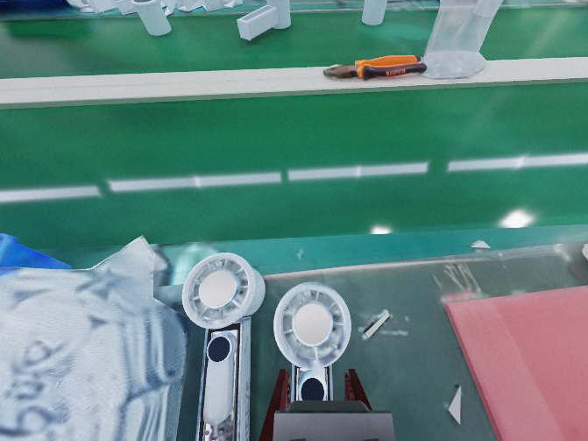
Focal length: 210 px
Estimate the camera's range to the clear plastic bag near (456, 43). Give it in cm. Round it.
~36 centimeters.
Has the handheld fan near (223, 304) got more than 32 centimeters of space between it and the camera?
No.
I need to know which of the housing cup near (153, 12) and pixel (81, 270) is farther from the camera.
The housing cup near (153, 12).
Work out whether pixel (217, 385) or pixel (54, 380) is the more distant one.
Pixel (217, 385).
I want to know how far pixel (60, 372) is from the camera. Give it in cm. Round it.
~13 centimeters.
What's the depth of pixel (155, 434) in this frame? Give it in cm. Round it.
~14 centimeters.
